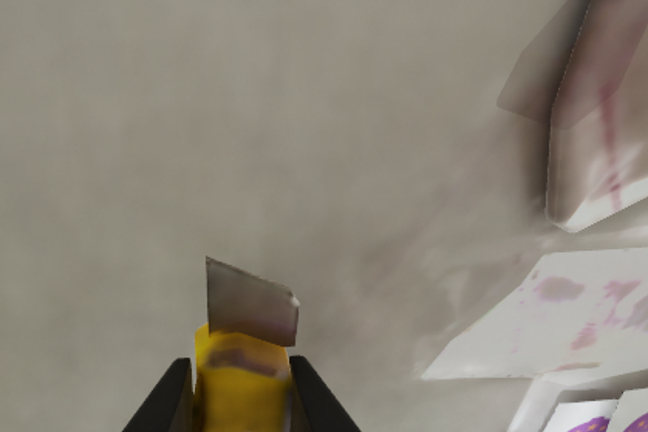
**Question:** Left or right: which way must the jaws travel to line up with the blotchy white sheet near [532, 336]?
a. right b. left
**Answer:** a

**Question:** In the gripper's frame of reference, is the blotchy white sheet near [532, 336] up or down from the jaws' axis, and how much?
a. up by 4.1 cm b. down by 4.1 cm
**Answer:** b

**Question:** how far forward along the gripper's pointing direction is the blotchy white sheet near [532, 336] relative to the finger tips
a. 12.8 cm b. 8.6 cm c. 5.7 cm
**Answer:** c

